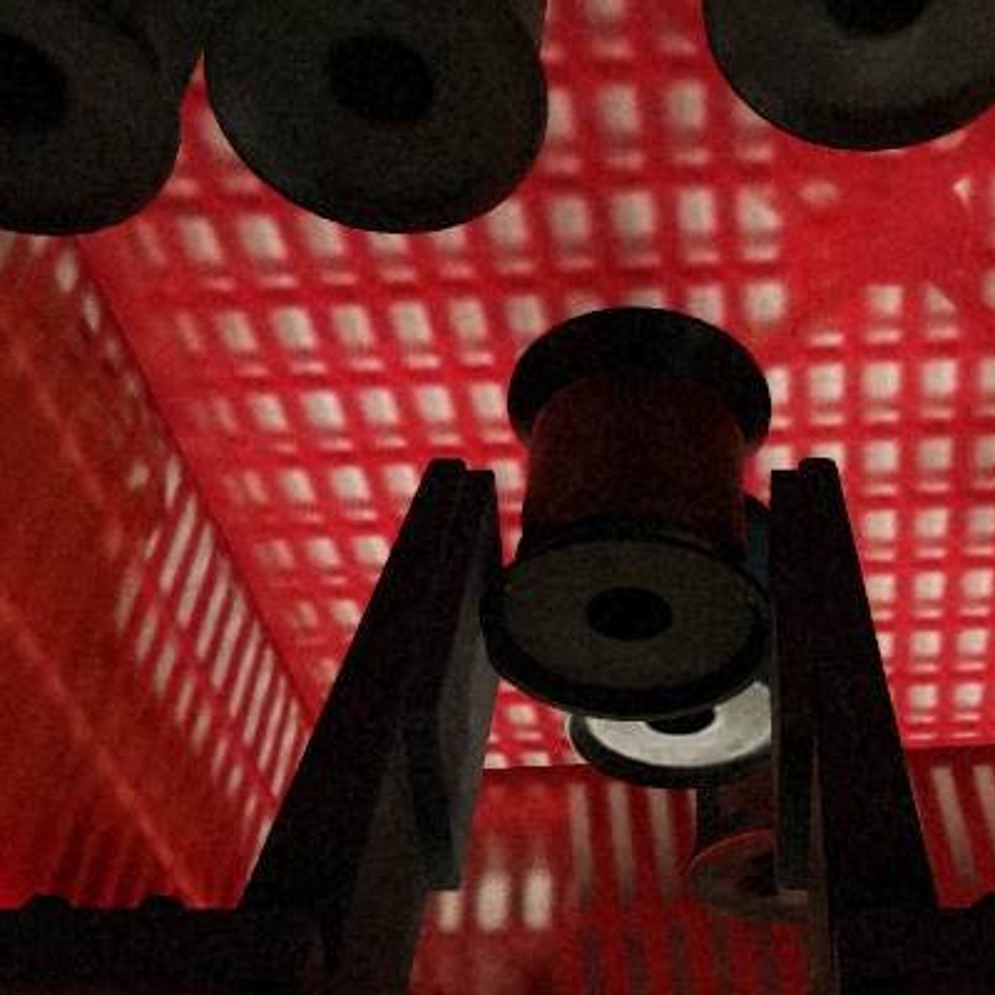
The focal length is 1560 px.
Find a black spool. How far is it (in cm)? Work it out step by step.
Location: (640, 486)
Edges: (625, 306), (625, 720)
Size in pixels = 720 - 306 = 414 px
Real size ≈ 4.6 cm
Distance from the camera = focal length * real size / size in pixels = 1560 * 4.6 / 414 = 17.3 cm
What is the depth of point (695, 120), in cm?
18.0
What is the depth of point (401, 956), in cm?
13.6
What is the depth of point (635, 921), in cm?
26.3
